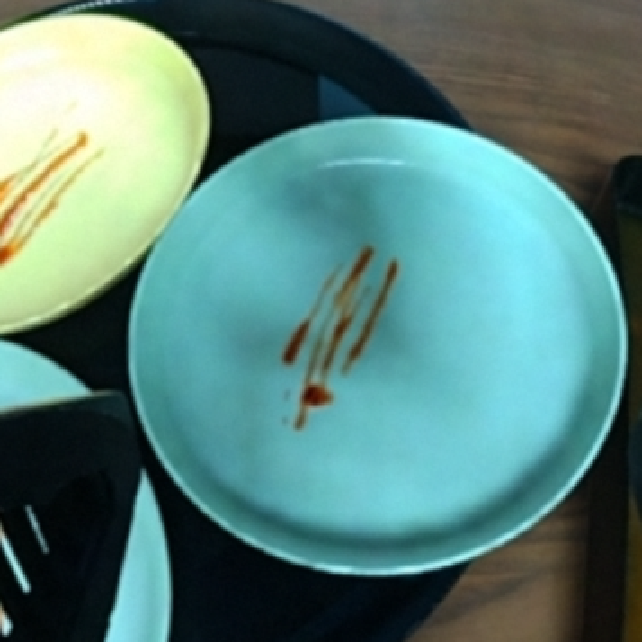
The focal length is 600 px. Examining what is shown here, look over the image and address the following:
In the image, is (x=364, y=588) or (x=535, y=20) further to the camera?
(x=535, y=20)

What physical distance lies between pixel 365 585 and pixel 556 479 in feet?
0.260

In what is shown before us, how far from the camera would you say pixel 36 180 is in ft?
0.849

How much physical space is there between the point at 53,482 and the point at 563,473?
0.170m

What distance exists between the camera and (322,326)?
0.231m

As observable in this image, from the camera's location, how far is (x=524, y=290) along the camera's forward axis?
0.229 m

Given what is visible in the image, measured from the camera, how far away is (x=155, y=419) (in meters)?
0.206

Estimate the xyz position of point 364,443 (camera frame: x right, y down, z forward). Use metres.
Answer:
(0.015, 0.044, 0.210)

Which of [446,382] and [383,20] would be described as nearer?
[446,382]

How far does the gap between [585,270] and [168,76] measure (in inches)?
8.75

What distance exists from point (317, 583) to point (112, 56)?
27.9cm

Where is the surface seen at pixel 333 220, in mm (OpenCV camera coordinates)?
(5, -43, 251)

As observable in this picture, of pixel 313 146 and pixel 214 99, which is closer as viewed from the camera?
pixel 313 146

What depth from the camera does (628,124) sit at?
31.4 cm

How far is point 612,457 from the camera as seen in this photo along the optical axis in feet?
0.656

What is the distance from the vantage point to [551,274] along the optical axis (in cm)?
23.1

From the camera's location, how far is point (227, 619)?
195 mm

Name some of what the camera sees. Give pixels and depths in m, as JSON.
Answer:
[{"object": "pale green plate", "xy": [328, 290], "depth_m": 0.237}]
